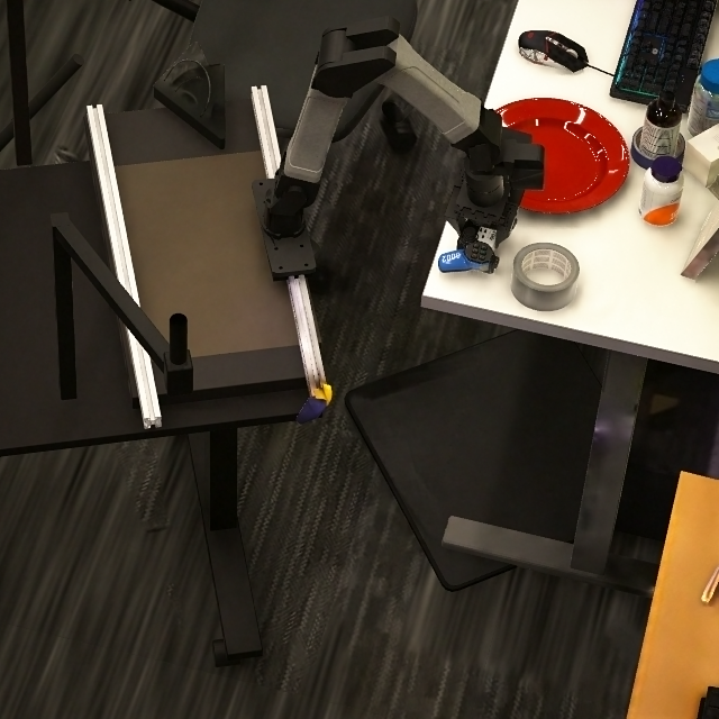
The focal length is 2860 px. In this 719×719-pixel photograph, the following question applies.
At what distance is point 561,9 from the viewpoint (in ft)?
15.999

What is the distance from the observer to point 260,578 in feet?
16.358

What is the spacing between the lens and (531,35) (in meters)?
4.786

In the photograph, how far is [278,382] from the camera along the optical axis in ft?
14.210

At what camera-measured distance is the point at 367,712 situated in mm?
4819

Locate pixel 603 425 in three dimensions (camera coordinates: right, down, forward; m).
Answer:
(0.401, 0.108, 4.687)

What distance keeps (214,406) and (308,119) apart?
45.7cm

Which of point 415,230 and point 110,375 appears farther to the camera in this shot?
point 415,230

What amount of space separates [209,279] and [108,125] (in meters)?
0.372

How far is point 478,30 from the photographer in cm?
589.5

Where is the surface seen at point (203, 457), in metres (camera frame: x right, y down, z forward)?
(-0.275, 0.174, 5.054)

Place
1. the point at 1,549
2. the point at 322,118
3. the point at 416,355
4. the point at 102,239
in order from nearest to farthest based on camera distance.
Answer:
the point at 322,118 → the point at 102,239 → the point at 1,549 → the point at 416,355

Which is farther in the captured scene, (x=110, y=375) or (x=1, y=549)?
(x=1, y=549)

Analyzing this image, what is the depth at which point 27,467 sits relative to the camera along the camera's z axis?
5115 mm

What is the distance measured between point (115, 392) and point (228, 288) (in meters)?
0.254

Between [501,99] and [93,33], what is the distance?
1371mm

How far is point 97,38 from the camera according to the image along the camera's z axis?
5.825 m
